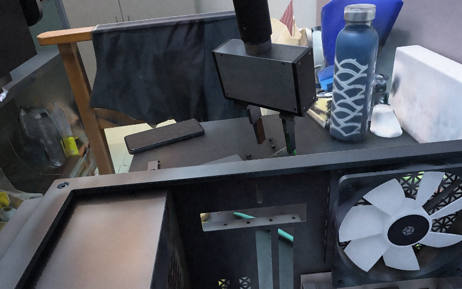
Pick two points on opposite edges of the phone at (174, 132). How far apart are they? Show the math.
Actual size ≈ 16.8 cm
Edges: (126, 146), (201, 125)
Size in pixels = sqrt((201 - 126)^2 + (146 - 125)^2) = 78 px
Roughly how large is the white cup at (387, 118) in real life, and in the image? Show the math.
Actual size ≈ 6.5 cm
Edges: (385, 137), (389, 106)
Size in pixels = sqrt((389 - 385)^2 + (137 - 106)^2) = 31 px
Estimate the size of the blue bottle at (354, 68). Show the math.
Actual size ≈ 22.3 cm
Edges: (348, 142), (358, 21)
Size in pixels = sqrt((358 - 348)^2 + (142 - 21)^2) = 121 px
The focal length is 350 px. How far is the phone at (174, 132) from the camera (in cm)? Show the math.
Depth = focal length * actual size / size in pixels = 350 * 16.8 / 78 = 75.4 cm
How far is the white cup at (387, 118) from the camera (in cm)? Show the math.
Depth = focal length * actual size / size in pixels = 350 * 6.5 / 31 = 73.4 cm
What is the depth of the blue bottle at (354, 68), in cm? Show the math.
Depth = focal length * actual size / size in pixels = 350 * 22.3 / 121 = 64.5 cm
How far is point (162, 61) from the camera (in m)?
1.133
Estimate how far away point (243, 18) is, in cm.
43.9
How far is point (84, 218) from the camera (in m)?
0.251
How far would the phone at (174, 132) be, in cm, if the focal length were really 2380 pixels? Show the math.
Depth = focal length * actual size / size in pixels = 2380 * 16.8 / 78 = 512.6 cm
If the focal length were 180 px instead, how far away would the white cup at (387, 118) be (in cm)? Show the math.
Depth = focal length * actual size / size in pixels = 180 * 6.5 / 31 = 37.7 cm
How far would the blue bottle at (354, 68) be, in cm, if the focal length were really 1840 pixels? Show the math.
Depth = focal length * actual size / size in pixels = 1840 * 22.3 / 121 = 339.1 cm
